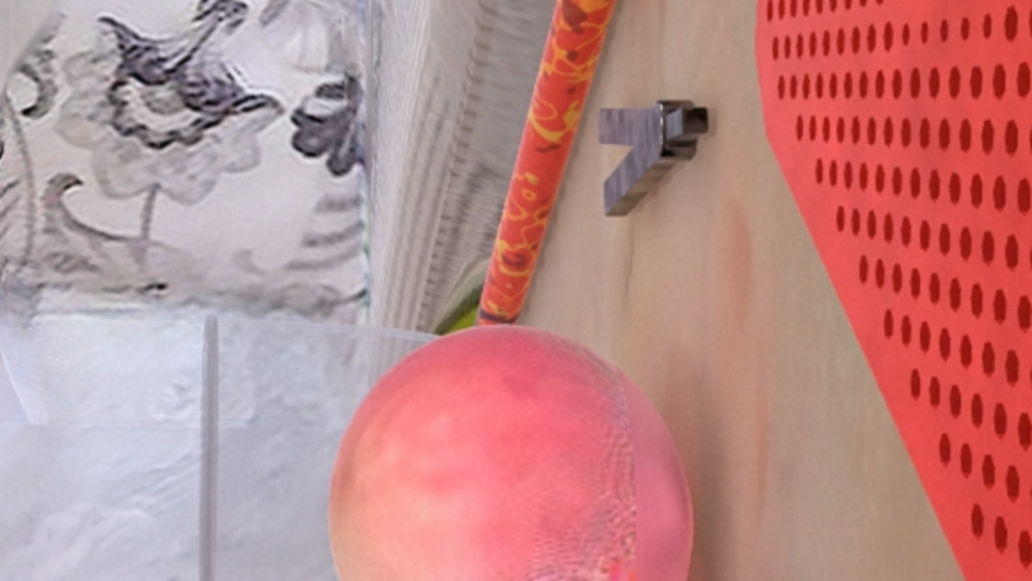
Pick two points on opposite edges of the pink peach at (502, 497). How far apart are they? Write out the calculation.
Physical span ≈ 6.7 cm
Edges: (328, 497), (690, 497)
Span in the image = 690 - 328 = 362 px
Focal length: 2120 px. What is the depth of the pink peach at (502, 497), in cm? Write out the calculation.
Depth = focal length * physical span / span in the image = 2120 * 6.7 / 362 = 39.2 cm
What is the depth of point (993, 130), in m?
0.232
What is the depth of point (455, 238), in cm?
160.4
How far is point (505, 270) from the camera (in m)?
0.634
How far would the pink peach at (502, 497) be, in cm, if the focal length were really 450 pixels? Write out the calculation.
Depth = focal length * physical span / span in the image = 450 * 6.7 / 362 = 8.3 cm
